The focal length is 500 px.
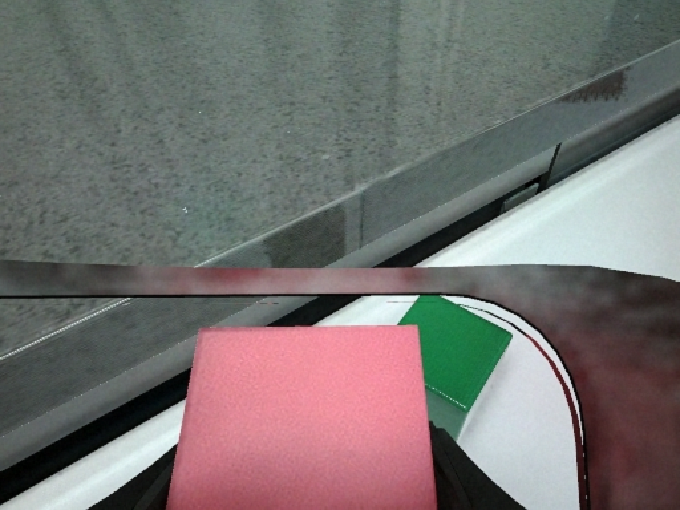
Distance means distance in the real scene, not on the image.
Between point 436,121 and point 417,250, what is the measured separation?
11.9 cm

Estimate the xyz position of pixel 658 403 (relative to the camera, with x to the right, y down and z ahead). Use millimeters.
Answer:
(15, 7, 24)

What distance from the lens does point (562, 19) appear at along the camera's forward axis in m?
0.37

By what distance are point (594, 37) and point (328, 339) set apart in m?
0.33

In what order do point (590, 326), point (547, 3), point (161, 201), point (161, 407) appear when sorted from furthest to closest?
point (547, 3) → point (161, 407) → point (161, 201) → point (590, 326)

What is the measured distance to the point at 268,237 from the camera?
219 mm

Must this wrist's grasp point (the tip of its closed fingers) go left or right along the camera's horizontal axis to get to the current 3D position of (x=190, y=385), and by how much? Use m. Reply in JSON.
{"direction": "left", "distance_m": 0.029}

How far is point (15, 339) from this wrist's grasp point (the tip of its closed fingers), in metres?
0.12

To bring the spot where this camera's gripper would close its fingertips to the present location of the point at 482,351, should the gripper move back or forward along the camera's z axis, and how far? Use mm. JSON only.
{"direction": "forward", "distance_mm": 86}

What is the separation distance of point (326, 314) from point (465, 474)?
0.789ft

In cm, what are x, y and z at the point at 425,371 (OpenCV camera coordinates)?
(3.8, 5.2, 22.5)

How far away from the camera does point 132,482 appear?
115mm

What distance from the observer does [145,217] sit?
0.23 m

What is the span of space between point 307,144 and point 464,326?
122 mm

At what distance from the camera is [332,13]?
37.9 cm

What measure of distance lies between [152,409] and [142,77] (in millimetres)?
205

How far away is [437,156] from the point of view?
25.7cm

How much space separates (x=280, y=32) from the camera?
357 millimetres

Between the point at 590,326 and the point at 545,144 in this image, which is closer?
the point at 590,326

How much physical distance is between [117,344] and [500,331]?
0.560 ft

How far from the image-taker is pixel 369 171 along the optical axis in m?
0.25

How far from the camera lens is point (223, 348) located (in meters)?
0.13

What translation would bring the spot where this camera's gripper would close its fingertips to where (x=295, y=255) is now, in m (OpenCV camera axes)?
(-0.013, -0.055, 0.092)

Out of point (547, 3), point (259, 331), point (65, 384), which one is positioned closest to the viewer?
point (259, 331)

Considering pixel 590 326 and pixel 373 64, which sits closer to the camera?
pixel 590 326

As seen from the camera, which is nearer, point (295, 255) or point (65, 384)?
point (65, 384)

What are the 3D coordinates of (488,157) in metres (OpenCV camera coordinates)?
(0.085, -0.056, 0.287)
